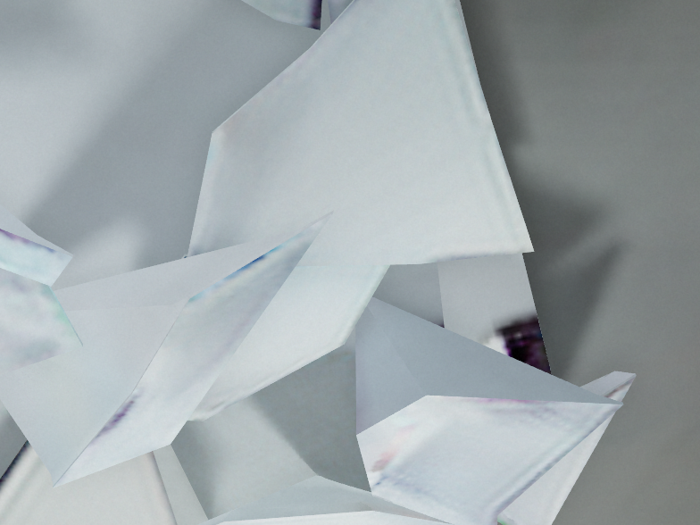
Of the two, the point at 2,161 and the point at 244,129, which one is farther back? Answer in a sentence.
I think the point at 2,161.
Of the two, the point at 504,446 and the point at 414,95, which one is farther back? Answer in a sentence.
I think the point at 504,446.
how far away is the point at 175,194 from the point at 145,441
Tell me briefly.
About 3.7 cm apart.
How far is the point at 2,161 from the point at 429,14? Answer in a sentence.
That's roughly 6.5 cm.
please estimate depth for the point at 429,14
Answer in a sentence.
That's 16.2 cm.
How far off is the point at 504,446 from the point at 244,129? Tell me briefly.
Close to 7.0 cm.
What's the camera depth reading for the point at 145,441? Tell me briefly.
Somewhere near 17.3 cm.
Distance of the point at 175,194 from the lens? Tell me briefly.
18.6 cm or so.
